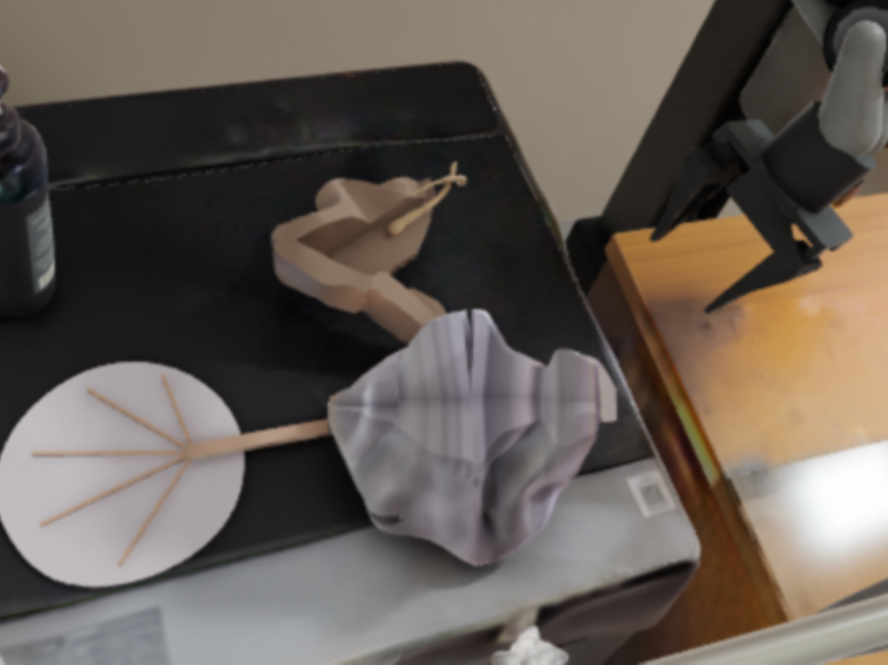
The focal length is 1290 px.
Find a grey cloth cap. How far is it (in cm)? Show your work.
Pixel: (468, 447)
Edge pixels: (374, 367), (560, 493)
Apparent size = sqrt((560 - 374)^2 + (493 - 367)^2) = 225 px
Real size ≈ 16.3 cm
Distance = focal length * real size / apparent size = 1290 * 16.3 / 225 = 93.5 cm
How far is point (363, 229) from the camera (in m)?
1.040
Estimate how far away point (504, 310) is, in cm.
108.6
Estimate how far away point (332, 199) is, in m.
1.029
